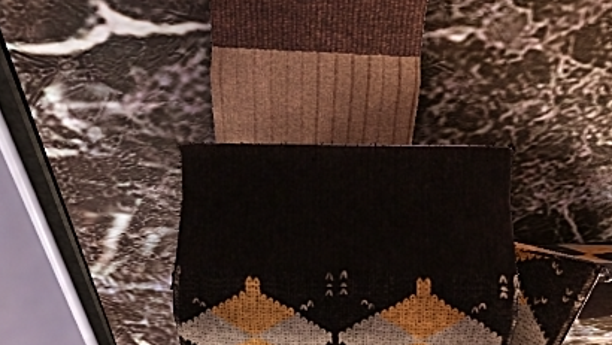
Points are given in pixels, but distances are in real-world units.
So how far is the point at (x=181, y=103) from the point at (x=224, y=215)? About 8.1 cm.
In this picture, how far from the camera is the point at (x=475, y=81)? About 13.7 cm.
If I'm looking through this camera, how far away is the point at (x=297, y=344)? About 8.6 cm.
Distance between the point at (x=529, y=129) and the point at (x=444, y=87) please About 3.9 cm.
Which one is closer to the lens, the point at (x=224, y=215) or the point at (x=529, y=129), in this image? The point at (x=224, y=215).
How far does the point at (x=181, y=103) lie from the point of view of this shot? About 14.8 cm.
